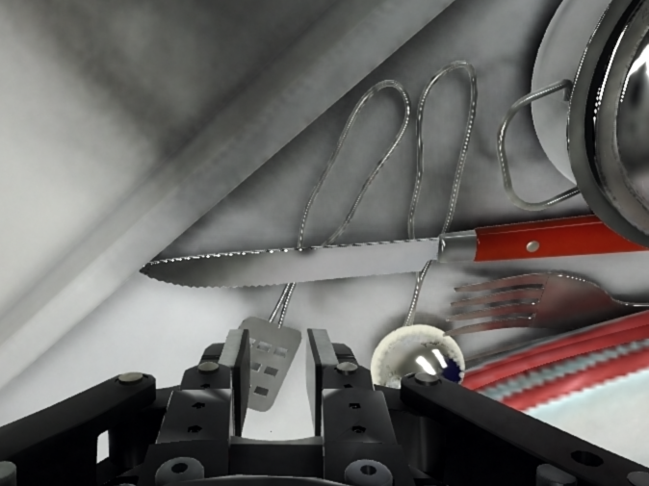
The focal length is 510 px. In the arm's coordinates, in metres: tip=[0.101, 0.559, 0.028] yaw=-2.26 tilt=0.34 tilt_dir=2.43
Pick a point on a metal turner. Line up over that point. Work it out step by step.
Metal turner: pixel (271, 328)
Where the gripper would land: (278, 297)
Gap right in the image ≈ -0.003 m
Gap up in the image ≈ -0.014 m
Image right, in the arm's axes = (cos(yaw), sin(yaw)) = (cos(-2.26), sin(-2.26)) = (-0.636, -0.772)
Image up, in the arm's axes = (-sin(yaw), cos(yaw)) = (0.772, -0.636)
Move = gap right × image right + gap up × image up = -0.003 × (-0.636, -0.772) + (-0.014) × (0.772, -0.636) = (-0.009, 0.011) m
Target = tip + move = (0.101, 0.559) + (-0.009, 0.011) = (0.092, 0.570) m
Distance to move = √((-0.009)² + 0.011²) = 0.014 m
Lined up before moving (within 0.02 m)? 0.014 < 0.02, so yes
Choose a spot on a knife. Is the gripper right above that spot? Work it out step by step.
Knife: pixel (302, 259)
Where the gripper would land: (278, 297)
Gap right in the image ≈ 0.009 m
Gap up in the image ≈ 0.020 m
Image right, in the arm's axes = (cos(yaw), sin(yaw)) = (cos(-2.26), sin(-2.26)) = (-0.636, -0.772)
Image up, in the arm's axes = (-sin(yaw), cos(yaw)) = (0.772, -0.636)
Move = gap right × image right + gap up × image up = 0.009 × (-0.636, -0.772) + 0.020 × (0.772, -0.636) = (0.010, -0.020) m
Target = tip + move = (0.101, 0.559) + (0.010, -0.020) = (0.111, 0.539) m
Distance to move = √(0.010² + (-0.020)²) = 0.022 m
Lined up (within 0.02 m)? 0.022 ≥ 0.02, so no
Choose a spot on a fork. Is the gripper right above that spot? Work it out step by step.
Fork: pixel (557, 298)
Where the gripper would land: (278, 297)
Gap right in the image ≈ 0.111 m
Gap up in the image ≈ 0.002 m
Image right, in the arm's axes = (cos(yaw), sin(yaw)) = (cos(-2.26), sin(-2.26)) = (-0.636, -0.772)
Image up, in the arm's axes = (-sin(yaw), cos(yaw)) = (0.772, -0.636)
Move = gap right × image right + gap up × image up = 0.111 × (-0.636, -0.772) + 0.002 × (0.772, -0.636) = (-0.069, -0.087) m
Target = tip + move = (0.101, 0.559) + (-0.069, -0.087) = (0.032, 0.472) m
Distance to move = √((-0.069)² + (-0.087)²) = 0.111 m
Lined up (within 0.02 m)? 0.111 ≥ 0.02, so no
